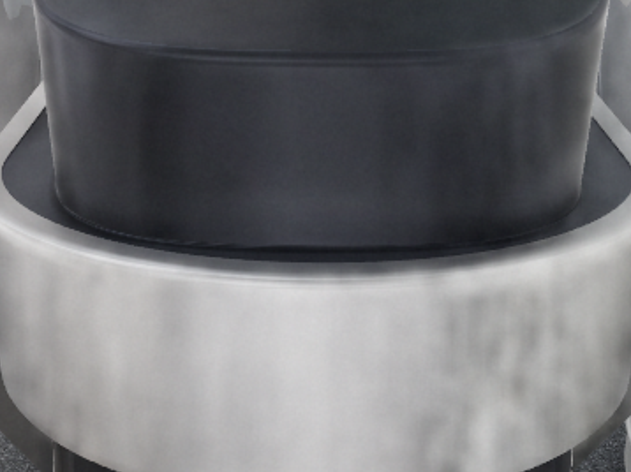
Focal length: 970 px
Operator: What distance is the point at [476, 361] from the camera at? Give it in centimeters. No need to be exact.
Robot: 12 cm.
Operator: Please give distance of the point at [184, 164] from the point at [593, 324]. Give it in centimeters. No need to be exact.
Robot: 5 cm.
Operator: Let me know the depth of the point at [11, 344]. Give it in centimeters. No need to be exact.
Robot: 13 cm.
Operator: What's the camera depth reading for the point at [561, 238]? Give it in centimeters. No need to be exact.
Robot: 12 cm.
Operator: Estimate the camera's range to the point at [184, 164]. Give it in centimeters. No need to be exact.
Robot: 11 cm.
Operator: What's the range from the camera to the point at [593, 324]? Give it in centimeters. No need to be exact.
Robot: 12 cm.
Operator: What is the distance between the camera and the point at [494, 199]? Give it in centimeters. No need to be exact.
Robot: 12 cm.
